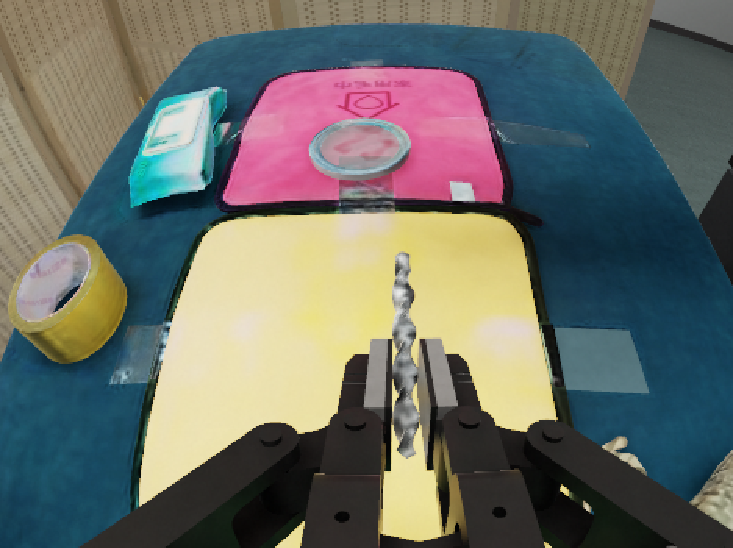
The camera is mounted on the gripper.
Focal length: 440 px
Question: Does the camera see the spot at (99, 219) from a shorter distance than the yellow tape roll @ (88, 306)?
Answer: no

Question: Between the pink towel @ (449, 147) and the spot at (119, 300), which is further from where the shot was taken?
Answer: pink towel @ (449, 147)

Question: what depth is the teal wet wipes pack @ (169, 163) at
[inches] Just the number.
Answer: 15.9

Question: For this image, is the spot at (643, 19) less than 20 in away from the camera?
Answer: no

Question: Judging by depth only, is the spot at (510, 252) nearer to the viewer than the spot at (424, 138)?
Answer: yes

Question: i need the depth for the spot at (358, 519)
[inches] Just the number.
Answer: 2.5

